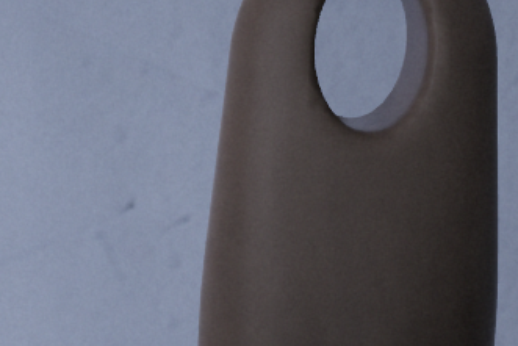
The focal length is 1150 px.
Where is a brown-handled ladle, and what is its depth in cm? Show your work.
Pixel: (398, 315)
Endpoints: (205, 248), (497, 248)
Span in the image = 497 - 205 = 292 px
Physical span: about 2.3 cm
Distance from the camera = focal length * physical span / span in the image = 1150 * 2.3 / 292 = 9.1 cm
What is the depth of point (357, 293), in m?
0.086
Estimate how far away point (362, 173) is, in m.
0.086
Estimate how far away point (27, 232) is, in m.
0.218
